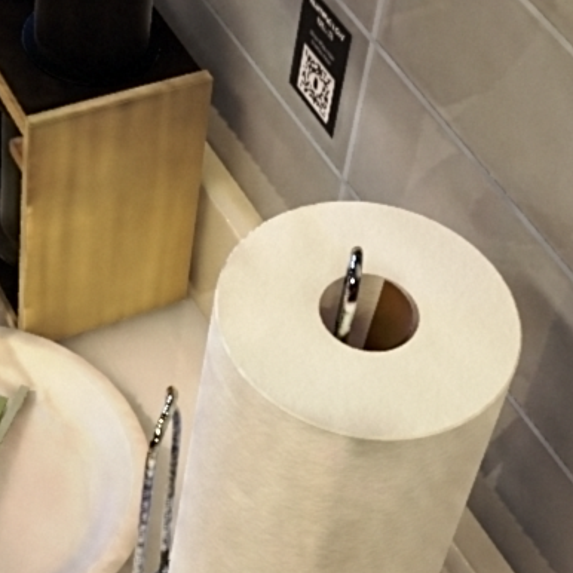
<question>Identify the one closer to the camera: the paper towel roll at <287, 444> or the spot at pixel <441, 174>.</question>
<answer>paper towel roll at <287, 444></answer>
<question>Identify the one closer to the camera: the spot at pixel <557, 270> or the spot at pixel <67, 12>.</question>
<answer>spot at pixel <557, 270></answer>
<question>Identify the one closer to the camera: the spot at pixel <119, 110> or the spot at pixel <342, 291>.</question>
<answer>spot at pixel <342, 291></answer>
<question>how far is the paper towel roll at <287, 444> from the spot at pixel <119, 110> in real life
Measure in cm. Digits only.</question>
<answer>34.3</answer>
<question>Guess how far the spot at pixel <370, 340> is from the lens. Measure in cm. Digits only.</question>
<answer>82.0</answer>
